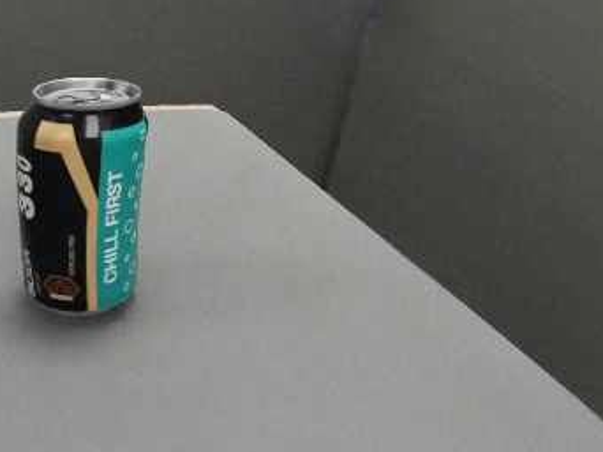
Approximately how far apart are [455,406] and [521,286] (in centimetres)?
96.1

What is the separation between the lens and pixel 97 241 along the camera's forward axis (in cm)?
27.5

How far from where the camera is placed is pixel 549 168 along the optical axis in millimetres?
1087

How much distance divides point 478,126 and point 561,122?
0.23 metres

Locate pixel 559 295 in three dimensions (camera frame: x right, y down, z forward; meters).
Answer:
(0.512, 0.137, 1.077)

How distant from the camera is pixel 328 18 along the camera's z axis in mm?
1575

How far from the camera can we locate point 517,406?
0.962 feet

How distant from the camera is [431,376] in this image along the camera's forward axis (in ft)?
1.01

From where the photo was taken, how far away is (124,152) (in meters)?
0.26

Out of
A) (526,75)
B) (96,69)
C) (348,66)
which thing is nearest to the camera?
(526,75)

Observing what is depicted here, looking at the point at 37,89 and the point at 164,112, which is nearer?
the point at 37,89

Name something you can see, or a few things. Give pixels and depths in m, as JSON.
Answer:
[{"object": "drink can", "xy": [99, 156], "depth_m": 0.255}]

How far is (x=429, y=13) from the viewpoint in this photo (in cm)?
137.2

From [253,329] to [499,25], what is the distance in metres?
1.09

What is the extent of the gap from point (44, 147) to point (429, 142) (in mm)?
1247

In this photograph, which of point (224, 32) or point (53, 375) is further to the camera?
point (224, 32)

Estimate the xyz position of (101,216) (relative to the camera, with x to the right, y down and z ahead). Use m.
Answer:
(-0.096, -0.005, 0.270)

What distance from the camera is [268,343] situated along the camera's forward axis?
310 millimetres
